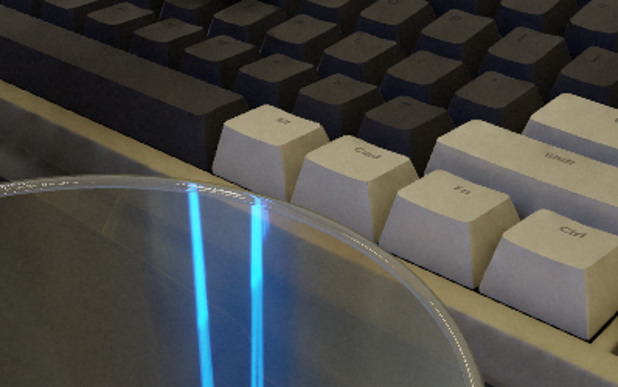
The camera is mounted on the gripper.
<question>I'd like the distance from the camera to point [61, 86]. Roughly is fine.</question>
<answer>11 in</answer>
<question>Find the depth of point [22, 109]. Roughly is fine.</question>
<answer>11 in</answer>
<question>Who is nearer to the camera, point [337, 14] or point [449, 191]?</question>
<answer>point [449, 191]</answer>
